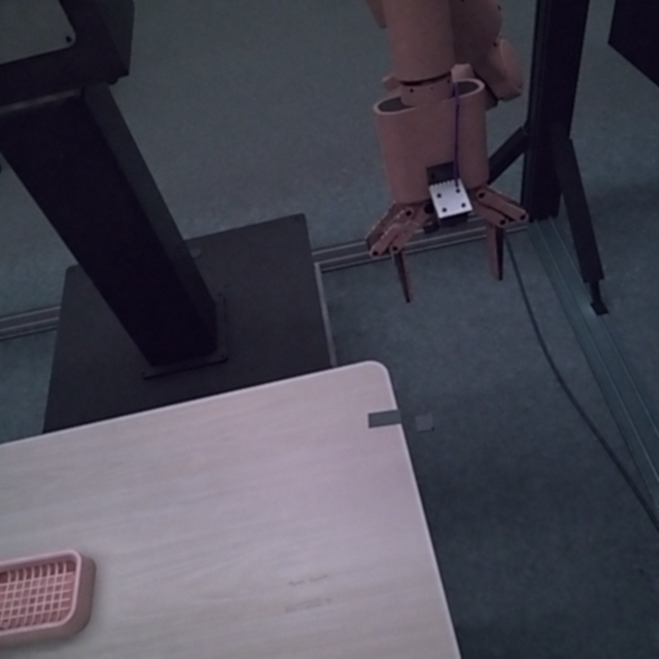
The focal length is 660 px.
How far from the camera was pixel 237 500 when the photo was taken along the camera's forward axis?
771mm

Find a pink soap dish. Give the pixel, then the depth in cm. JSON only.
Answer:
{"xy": [56, 582], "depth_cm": 73.1}

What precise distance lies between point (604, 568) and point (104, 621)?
3.066 feet

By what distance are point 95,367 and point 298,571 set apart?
779mm

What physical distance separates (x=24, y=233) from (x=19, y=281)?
0.725 feet

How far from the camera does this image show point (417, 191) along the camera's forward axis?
55.8 centimetres

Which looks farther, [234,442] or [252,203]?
[252,203]

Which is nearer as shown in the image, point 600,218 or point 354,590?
point 354,590

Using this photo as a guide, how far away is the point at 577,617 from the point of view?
119.6cm

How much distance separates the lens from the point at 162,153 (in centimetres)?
226.9

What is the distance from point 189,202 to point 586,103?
1280mm

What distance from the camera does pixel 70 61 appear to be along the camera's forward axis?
2.530ft

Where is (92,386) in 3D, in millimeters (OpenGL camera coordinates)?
(-469, -113, -1297)

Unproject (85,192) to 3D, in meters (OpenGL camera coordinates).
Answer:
(-0.348, 0.196, -0.939)

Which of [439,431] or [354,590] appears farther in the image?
[439,431]

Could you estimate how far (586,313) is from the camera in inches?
61.41

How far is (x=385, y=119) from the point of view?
524 mm

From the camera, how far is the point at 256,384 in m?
1.23
